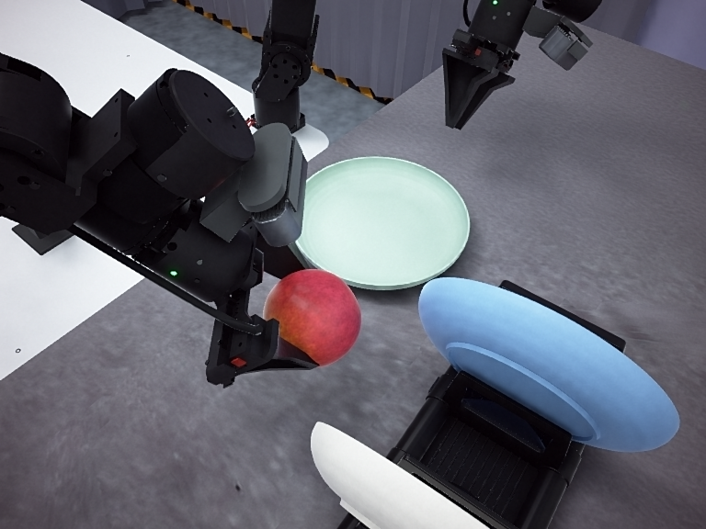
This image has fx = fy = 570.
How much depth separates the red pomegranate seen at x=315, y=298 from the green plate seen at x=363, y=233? approx. 9.1 inches
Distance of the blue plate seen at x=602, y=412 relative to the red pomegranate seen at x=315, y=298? approx. 8.1 inches
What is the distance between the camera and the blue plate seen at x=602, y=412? approx. 14.1 inches
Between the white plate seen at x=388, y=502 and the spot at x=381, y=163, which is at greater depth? the spot at x=381, y=163
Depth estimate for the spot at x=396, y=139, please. approx. 30.6 inches
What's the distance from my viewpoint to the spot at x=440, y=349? approx. 18.1 inches
